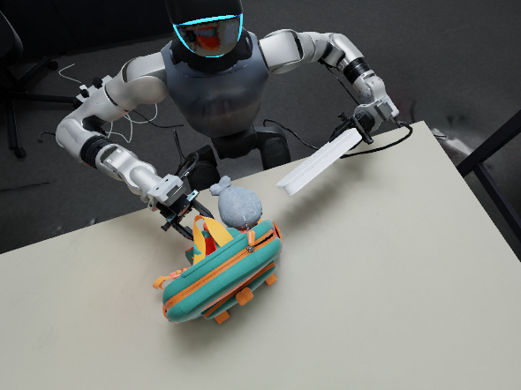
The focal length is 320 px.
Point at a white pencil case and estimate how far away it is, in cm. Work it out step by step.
Pixel: (293, 186)
Opposite edges: (281, 192), (357, 131)
Apparent span = sqrt((357 - 281)**2 + (192 - 131)**2) = 97 px
Actual span ~ 20.1 cm
Distance from the camera = focal length * actual span / apparent span = 320 * 20.1 / 97 = 66.3 cm
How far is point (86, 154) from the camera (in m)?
0.617
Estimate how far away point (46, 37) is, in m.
1.820
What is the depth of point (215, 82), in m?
0.627
